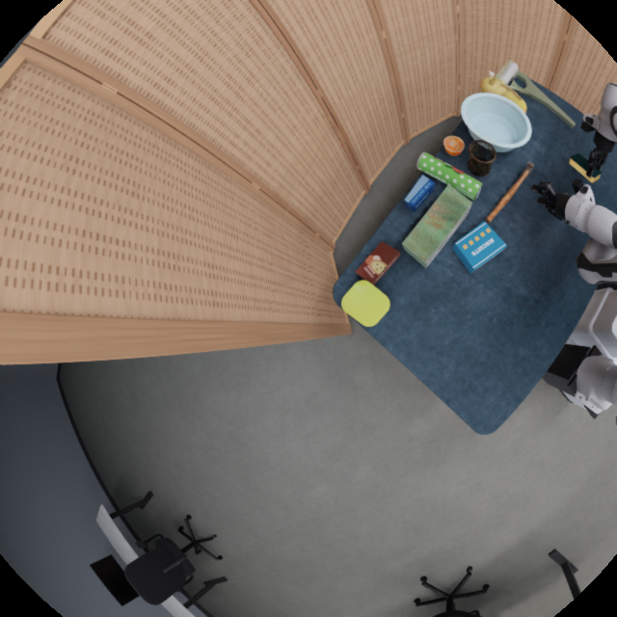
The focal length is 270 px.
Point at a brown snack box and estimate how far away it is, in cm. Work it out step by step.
Pixel: (384, 261)
Endpoints: (369, 254), (387, 270)
Apparent size = √((387 - 369)² + (270 - 254)²) = 24 px
Real size ≈ 7.7 cm
Depth = focal length · real size / apparent size = 270 · 7.7 / 24 = 86.6 cm
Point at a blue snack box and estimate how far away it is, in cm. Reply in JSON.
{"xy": [488, 245], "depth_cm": 68.1}
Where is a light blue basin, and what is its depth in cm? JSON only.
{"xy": [477, 109], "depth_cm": 68.6}
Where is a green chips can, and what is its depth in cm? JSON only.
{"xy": [449, 174], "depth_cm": 72.0}
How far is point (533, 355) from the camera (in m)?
0.646
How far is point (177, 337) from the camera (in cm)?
45.5
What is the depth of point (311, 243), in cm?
136.0
